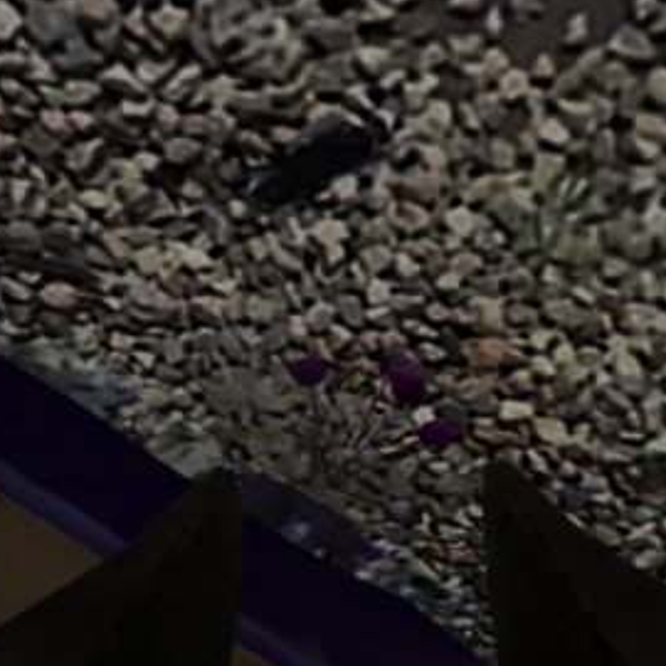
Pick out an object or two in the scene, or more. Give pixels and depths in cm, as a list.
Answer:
- purple sprig [440,435]: 17.2 cm

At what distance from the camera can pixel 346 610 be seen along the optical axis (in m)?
0.179

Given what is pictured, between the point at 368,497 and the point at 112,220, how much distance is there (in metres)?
0.064

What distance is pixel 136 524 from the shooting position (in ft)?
0.526

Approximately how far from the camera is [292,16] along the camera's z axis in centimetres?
14.4

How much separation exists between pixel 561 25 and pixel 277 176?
0.148 feet

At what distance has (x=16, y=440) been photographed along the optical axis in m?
0.156

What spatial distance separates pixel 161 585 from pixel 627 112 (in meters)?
0.098

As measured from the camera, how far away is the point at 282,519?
7.22 inches

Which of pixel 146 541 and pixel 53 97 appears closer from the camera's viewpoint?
pixel 146 541

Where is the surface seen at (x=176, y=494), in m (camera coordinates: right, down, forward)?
(-0.026, 0.027, 0.171)

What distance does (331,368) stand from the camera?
17.0 cm

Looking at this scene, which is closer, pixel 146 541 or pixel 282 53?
pixel 146 541

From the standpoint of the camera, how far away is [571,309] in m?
0.163

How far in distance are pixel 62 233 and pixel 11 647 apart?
0.089 metres

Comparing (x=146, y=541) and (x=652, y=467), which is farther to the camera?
(x=652, y=467)

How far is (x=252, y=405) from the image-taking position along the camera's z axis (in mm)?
174

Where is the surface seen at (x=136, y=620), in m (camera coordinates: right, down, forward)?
(-0.018, 0.026, 0.093)
